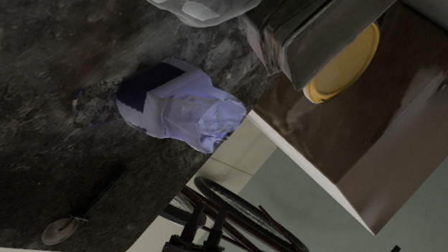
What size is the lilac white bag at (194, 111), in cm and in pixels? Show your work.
Real size ≈ 19.3 cm
Endpoints: (126, 78), (234, 131)
Size in pixels = √((234 − 126)² + (131 − 78)²) = 120 px
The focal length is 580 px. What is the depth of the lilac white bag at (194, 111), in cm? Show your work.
Depth = focal length × real size ÷ size in pixels = 580 × 19.3 ÷ 120 = 93.3 cm
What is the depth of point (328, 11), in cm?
104.8
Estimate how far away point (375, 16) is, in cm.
104.0
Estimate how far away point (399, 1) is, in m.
1.31
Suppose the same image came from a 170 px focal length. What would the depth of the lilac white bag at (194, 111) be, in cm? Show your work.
Depth = focal length × real size ÷ size in pixels = 170 × 19.3 ÷ 120 = 27.3 cm
